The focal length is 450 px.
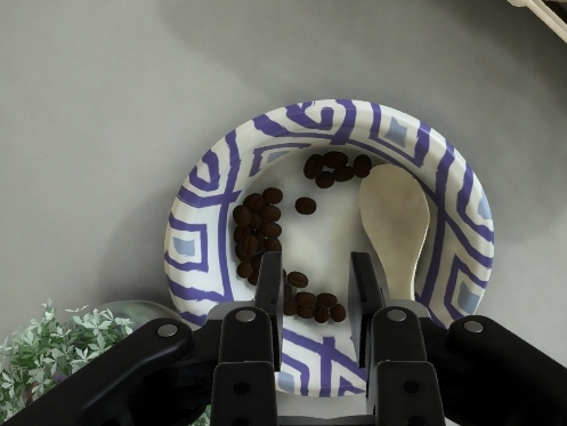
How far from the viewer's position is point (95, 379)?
0.083 meters

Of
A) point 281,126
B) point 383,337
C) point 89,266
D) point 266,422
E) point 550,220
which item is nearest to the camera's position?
point 266,422

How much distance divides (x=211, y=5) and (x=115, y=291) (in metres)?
0.163

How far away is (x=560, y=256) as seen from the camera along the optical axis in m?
0.223

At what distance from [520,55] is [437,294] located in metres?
0.127

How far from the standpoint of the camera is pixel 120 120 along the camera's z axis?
0.681 feet

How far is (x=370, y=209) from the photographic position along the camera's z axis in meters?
0.215

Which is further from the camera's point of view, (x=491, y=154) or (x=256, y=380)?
(x=491, y=154)

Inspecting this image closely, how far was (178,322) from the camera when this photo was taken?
103 mm

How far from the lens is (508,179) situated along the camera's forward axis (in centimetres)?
21.0

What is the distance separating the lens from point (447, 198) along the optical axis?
0.611 feet

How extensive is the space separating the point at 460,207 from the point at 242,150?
3.75 inches

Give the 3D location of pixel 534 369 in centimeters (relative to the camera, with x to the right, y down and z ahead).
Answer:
(5.3, 3.3, 8.0)

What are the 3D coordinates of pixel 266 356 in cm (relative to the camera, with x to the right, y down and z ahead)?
(-0.4, 3.0, 9.1)

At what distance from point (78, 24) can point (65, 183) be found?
8.3 cm

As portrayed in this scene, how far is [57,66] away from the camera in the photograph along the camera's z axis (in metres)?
0.198

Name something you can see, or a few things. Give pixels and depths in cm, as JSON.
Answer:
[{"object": "white spoon", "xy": [395, 216], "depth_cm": 21.0}]
